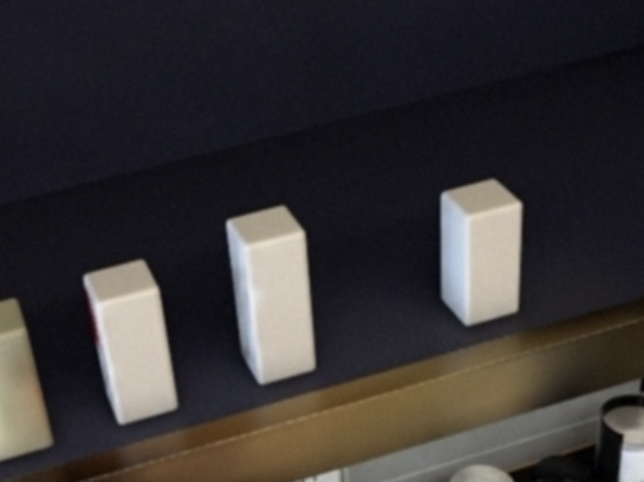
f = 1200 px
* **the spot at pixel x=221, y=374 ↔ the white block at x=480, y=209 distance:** 179 mm
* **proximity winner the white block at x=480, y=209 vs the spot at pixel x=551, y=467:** the white block at x=480, y=209
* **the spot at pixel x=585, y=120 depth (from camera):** 951 mm
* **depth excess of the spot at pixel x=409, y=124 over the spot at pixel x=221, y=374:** 252 mm
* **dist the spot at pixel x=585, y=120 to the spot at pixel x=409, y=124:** 133 mm
